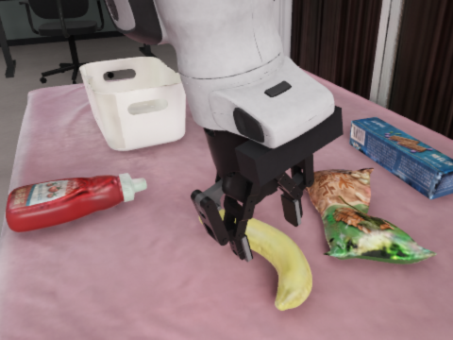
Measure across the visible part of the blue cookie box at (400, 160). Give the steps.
Real size: about 6.8 cm
Edge pixels: (393, 174), (413, 137)
Apparent size = sqrt((413 - 393)^2 + (174 - 137)^2) = 42 px
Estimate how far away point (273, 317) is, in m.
0.40
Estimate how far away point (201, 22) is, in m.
0.28
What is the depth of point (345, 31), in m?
1.09
